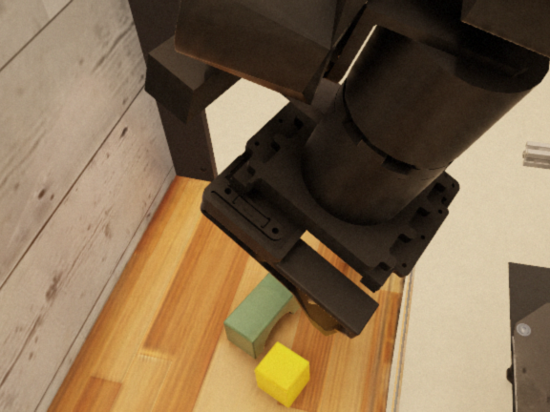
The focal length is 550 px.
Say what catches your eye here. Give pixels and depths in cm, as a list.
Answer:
- yellow cube [279, 375]: 39.0 cm
- green arch block [255, 319]: 42.0 cm

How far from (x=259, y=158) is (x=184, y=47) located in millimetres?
90

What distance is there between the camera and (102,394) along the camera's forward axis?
419mm

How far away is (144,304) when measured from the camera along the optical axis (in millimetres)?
471

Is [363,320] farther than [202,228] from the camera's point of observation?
No

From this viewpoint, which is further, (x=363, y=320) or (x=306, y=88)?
(x=363, y=320)

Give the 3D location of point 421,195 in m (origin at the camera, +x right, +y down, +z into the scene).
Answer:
(0.074, -0.006, 0.275)

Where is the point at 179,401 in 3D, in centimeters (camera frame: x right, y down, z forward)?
(-7.2, 14.7, 41.2)

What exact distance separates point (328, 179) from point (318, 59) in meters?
0.074

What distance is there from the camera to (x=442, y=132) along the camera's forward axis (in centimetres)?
18.8

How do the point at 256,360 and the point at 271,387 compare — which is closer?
the point at 271,387

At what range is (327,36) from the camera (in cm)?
16.9

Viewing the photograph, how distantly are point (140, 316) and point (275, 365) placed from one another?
0.135 m

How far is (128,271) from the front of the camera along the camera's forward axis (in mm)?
496

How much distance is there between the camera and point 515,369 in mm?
384

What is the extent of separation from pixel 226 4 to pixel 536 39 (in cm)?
8.8

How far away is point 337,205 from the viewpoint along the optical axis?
24.7cm

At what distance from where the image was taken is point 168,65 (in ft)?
0.747
